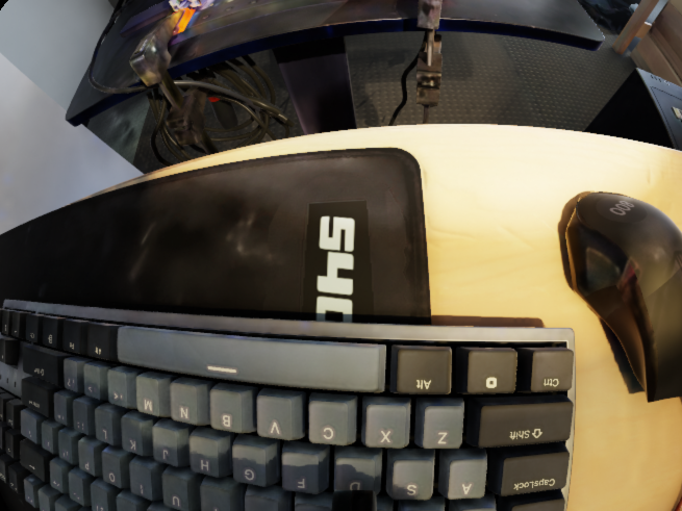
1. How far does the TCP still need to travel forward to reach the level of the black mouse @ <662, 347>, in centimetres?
about 2.6 centimetres
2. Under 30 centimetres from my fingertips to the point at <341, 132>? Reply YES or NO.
YES
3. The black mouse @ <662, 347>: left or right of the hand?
right
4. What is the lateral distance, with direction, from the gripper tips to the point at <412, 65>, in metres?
right by 0.041 metres
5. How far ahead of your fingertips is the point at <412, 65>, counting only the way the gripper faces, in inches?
about 11.0 inches
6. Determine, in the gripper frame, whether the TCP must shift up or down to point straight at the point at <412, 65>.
up
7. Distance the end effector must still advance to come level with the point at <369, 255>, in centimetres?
about 6.7 centimetres
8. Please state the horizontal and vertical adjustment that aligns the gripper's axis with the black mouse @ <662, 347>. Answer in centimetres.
right by 13.0 centimetres / up by 4.1 centimetres
